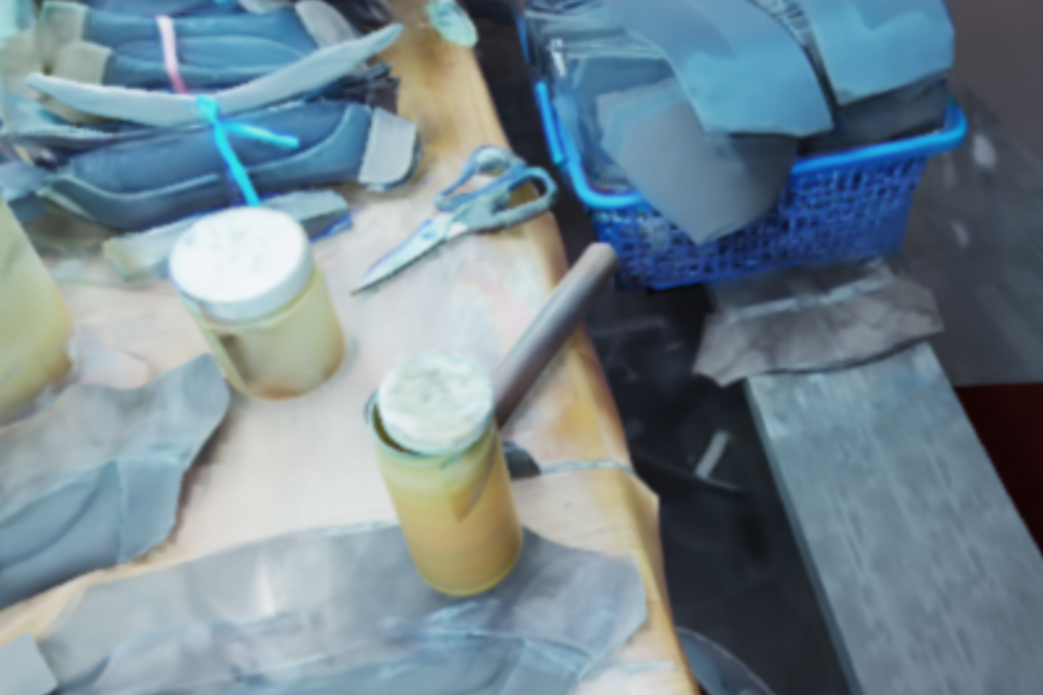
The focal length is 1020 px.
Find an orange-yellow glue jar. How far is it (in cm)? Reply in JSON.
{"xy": [456, 534], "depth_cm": 52.9}
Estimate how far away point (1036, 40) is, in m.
2.340
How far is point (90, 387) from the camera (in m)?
0.668
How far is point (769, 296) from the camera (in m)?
1.138
